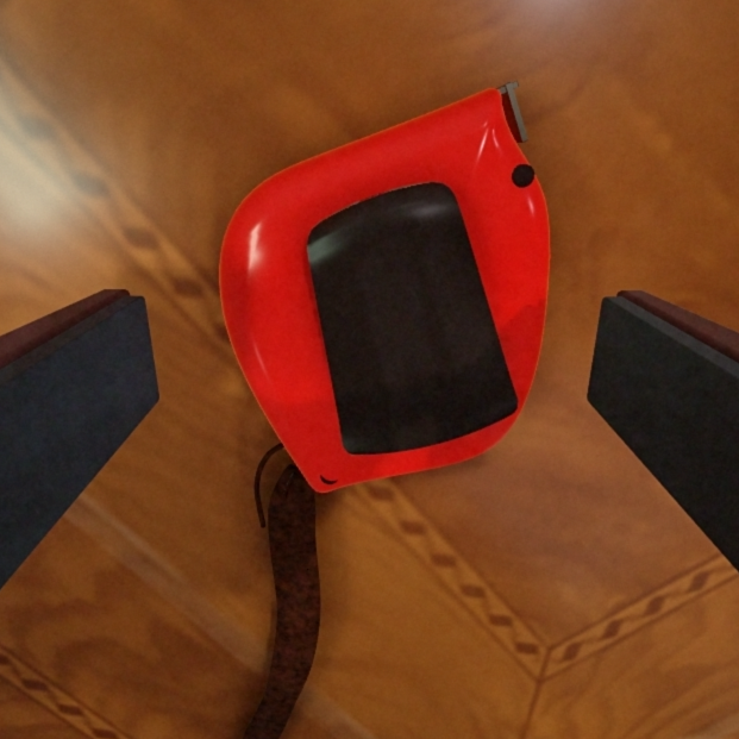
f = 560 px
**Question:** Estimate, in the real 3D scene, the distance from the red tape measure near (424, 213) to the point at (488, 438). Report lengths in centimeters. No need to be exact. Return JSON.
**Answer:** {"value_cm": 6}

**Question:** What depth would a depth sensor at the camera report for the red tape measure near (424, 213)? Report lengths in centimeters. No need to be exact. Return JSON.
**Answer:** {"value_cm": 10}

**Question:** Does the camera see the point at (637, 633) at a greater distance than the point at (488, 438)? Return JSON.
**Answer:** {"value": true}

**Question:** please estimate depth for the point at (256, 99)
Report lengths in centimeters. No need to be exact. Return JSON.
**Answer:** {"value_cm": 13}

**Question:** Report the depth value at the point at (390, 488). Report lengths in centimeters. No need to be exact. Return JSON.
**Answer:** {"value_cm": 17}

**Question:** the depth at the point at (82, 262)? Report lengths in centimeters. No need to be exact. Return JSON.
**Answer:** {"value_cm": 15}

